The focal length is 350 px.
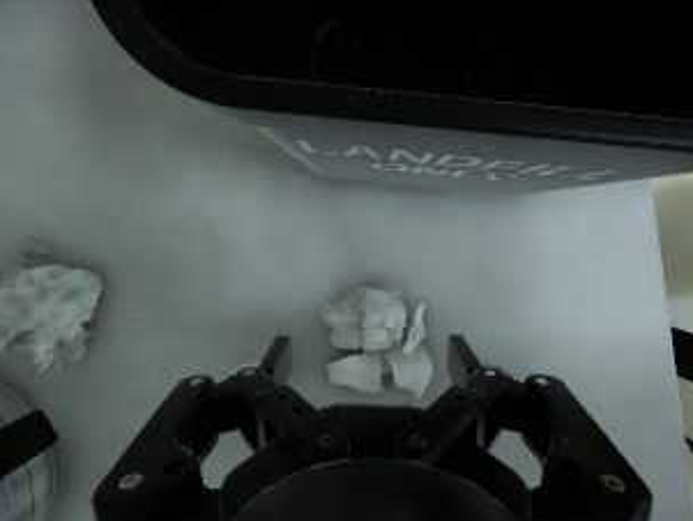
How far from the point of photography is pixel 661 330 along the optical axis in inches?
8.82

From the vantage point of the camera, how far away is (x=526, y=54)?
0.211 m

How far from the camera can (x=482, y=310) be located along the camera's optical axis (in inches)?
9.08

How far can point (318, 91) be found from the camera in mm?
65

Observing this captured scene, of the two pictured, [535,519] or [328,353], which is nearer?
[535,519]

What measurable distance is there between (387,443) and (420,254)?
143 millimetres

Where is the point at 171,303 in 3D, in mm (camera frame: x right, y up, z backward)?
(-117, -28, -244)

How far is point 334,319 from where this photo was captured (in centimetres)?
23.0

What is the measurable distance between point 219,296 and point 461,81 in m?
0.213

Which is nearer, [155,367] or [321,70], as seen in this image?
[321,70]

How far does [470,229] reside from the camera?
22.6 centimetres

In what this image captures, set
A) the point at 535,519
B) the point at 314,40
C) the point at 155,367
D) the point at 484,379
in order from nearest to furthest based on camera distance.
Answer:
1. the point at 535,519
2. the point at 484,379
3. the point at 314,40
4. the point at 155,367

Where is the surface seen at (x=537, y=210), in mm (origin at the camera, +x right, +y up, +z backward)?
(129, 34, -222)

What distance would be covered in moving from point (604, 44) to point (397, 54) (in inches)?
4.55

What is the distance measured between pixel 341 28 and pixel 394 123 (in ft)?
0.638

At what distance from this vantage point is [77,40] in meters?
0.232

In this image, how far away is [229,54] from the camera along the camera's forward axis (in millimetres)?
119
